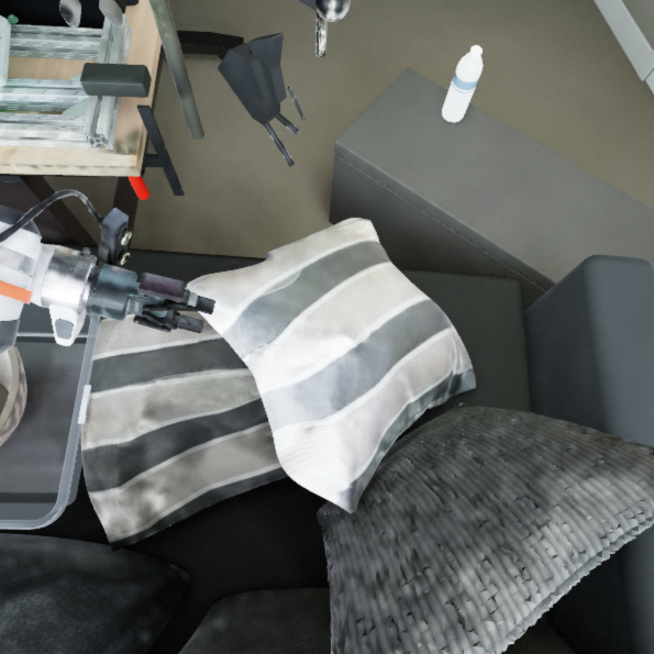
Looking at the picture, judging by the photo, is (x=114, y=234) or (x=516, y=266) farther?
(x=516, y=266)

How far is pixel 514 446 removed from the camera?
0.640 metres

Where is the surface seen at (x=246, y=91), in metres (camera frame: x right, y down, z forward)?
(-0.154, -0.449, 0.880)

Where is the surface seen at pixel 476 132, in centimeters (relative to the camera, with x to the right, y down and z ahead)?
(41.7, -54.3, 129.3)

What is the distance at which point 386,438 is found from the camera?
0.730 metres

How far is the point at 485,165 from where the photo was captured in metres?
1.253

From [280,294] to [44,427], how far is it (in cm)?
57.2

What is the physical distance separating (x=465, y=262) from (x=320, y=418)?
0.809 m

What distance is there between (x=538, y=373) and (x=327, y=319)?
0.533 metres

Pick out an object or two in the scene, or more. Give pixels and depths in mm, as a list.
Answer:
- water bottle (454, 98): 1228 mm
- grey pillow (430, 568): 503 mm
- striped pillow (332, 394): 676 mm

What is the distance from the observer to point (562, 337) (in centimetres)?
88.7

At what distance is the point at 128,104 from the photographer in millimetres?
824

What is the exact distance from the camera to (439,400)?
0.889m

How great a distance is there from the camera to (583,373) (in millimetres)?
806

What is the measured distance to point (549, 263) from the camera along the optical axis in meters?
1.151

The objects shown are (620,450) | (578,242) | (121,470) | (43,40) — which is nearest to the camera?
(620,450)

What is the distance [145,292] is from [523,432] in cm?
56.8

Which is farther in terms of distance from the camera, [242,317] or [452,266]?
[452,266]
